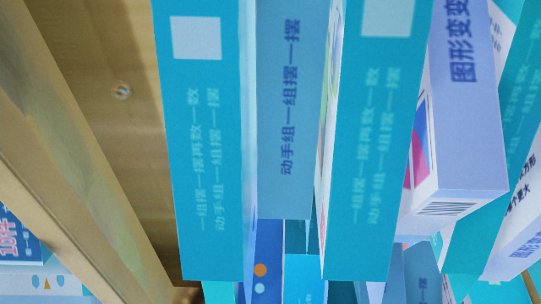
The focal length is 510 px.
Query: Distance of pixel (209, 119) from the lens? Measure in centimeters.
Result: 17.2 cm
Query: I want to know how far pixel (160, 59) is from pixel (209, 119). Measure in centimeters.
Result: 2.6 cm
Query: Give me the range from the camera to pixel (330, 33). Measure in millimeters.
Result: 199 mm
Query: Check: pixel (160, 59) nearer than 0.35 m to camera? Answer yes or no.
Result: yes
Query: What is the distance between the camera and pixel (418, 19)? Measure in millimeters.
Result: 154 mm
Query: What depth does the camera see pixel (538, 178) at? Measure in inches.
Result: 7.6 in
